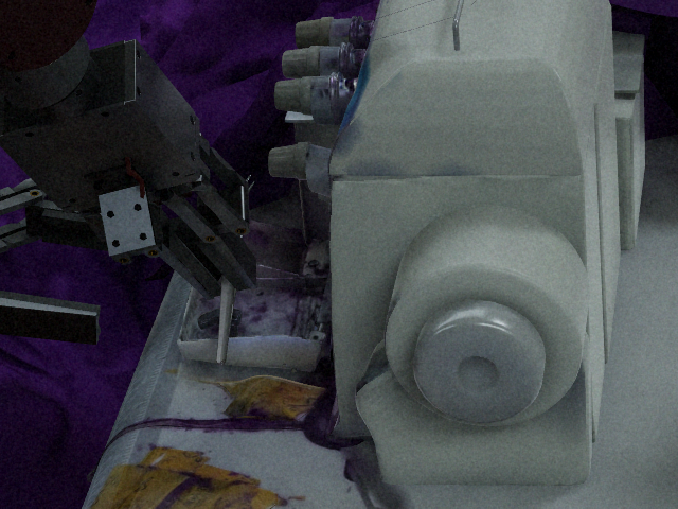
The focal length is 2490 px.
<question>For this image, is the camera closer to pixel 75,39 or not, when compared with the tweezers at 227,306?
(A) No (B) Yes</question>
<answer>B</answer>
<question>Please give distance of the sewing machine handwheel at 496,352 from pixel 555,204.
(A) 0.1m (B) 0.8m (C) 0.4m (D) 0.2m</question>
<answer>A</answer>
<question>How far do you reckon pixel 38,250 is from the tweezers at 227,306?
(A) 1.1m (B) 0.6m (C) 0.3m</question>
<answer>A</answer>
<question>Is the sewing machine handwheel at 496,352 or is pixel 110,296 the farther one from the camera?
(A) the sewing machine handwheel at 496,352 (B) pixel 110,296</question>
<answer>B</answer>
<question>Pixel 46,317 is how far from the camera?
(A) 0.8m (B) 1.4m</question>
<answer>B</answer>
